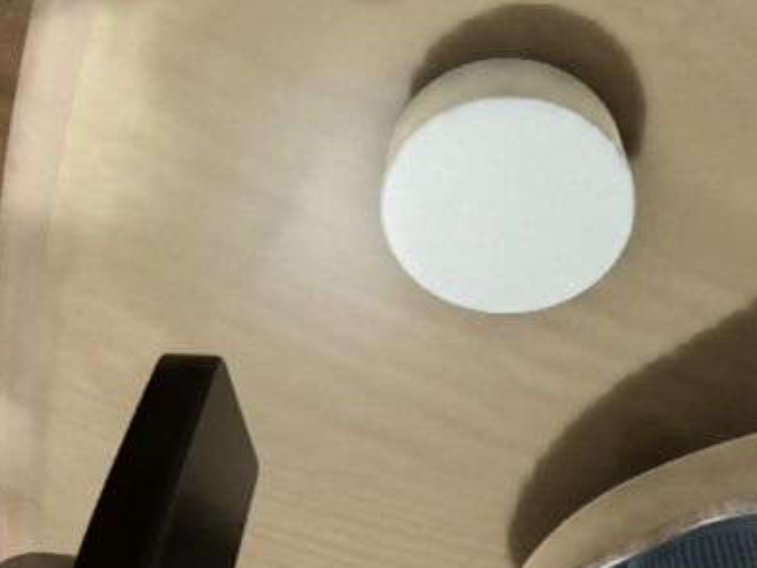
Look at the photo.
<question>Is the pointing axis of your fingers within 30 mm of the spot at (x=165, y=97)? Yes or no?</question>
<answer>No.</answer>
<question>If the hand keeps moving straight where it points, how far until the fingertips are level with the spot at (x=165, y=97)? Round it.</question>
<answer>2 in.</answer>
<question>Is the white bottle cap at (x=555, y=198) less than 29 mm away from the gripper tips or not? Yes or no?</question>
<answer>No.</answer>
